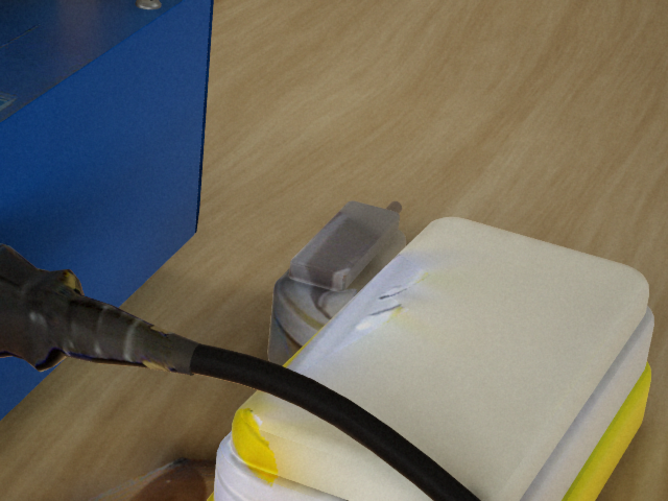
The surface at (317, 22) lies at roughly 727 mm from the camera.
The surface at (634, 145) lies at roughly 643 mm from the camera.
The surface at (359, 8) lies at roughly 747 mm from the camera.
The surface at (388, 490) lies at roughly 362 mm from the camera.
